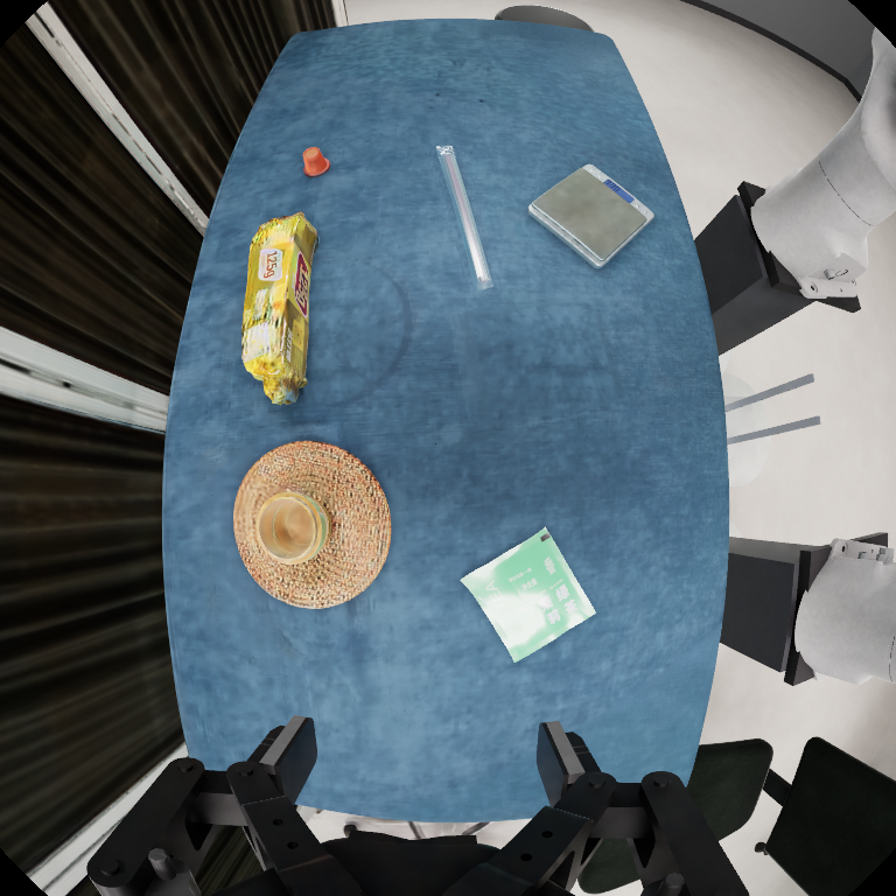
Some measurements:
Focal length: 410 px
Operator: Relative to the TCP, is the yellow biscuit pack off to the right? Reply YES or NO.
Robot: NO
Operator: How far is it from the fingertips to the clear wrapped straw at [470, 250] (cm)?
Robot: Around 39.8 cm
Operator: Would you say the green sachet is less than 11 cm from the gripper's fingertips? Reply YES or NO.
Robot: NO
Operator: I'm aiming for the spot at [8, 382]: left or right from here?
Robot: Left
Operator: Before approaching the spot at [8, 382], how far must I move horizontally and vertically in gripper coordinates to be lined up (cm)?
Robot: Left by 38.0 cm, up by 17.9 cm
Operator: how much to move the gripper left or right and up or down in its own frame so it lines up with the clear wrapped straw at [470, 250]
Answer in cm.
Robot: Right by 3.1 cm, up by 33.6 cm
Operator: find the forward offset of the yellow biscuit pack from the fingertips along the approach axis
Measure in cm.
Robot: Around 17.3 cm
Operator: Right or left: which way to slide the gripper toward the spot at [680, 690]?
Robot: Right
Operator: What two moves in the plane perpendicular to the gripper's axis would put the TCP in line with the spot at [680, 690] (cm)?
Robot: Right by 25.5 cm, down by 11.9 cm
